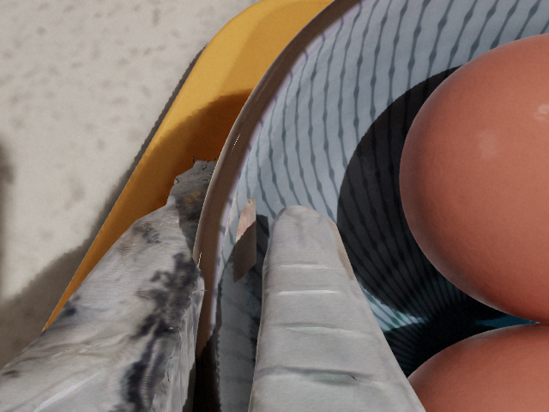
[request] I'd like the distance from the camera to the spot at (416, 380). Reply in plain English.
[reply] The spot at (416, 380) lies at roughly 0.114 m from the camera.
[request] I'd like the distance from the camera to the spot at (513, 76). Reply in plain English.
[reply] The spot at (513, 76) lies at roughly 0.105 m from the camera.
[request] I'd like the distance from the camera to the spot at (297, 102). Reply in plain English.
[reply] The spot at (297, 102) lies at roughly 0.110 m from the camera.
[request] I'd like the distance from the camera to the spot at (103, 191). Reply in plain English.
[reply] The spot at (103, 191) lies at roughly 0.189 m from the camera.
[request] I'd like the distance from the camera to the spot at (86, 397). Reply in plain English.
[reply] The spot at (86, 397) lies at roughly 0.063 m from the camera.
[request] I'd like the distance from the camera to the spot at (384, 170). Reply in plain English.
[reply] The spot at (384, 170) lies at roughly 0.139 m from the camera.
